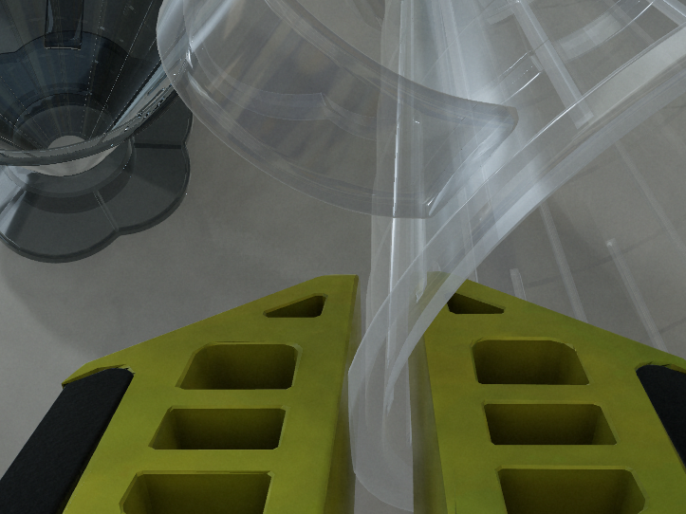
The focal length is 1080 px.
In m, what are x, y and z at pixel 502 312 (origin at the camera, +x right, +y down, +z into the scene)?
(0.017, 0.006, 0.115)

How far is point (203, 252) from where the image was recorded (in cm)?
40.4

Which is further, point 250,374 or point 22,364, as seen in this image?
point 22,364

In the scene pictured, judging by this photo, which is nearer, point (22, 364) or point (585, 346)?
point (585, 346)

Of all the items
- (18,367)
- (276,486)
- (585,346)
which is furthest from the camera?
(18,367)

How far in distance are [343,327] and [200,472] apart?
0.096 ft

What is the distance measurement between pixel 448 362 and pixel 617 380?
0.62 inches

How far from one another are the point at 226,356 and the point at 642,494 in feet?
0.149

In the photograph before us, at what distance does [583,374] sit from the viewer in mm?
101

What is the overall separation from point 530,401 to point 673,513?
0.019 m

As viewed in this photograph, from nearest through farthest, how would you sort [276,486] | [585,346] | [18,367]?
1. [276,486]
2. [585,346]
3. [18,367]

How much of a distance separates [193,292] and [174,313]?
1.1 centimetres

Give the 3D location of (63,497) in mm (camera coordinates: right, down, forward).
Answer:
(-21, 18, 83)

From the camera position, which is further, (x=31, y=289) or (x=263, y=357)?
(x=31, y=289)

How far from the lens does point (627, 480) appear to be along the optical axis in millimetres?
85

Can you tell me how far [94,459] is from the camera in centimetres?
8.8

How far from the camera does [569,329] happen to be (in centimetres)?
10.9

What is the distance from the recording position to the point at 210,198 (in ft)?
1.360

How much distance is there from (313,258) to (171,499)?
32.0cm

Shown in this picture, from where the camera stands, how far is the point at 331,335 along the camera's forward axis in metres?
0.109

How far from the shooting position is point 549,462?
3.37 inches

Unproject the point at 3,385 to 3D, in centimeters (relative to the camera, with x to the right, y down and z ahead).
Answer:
(-11.7, 4.4, 37.5)

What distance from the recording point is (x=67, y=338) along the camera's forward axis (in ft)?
1.261
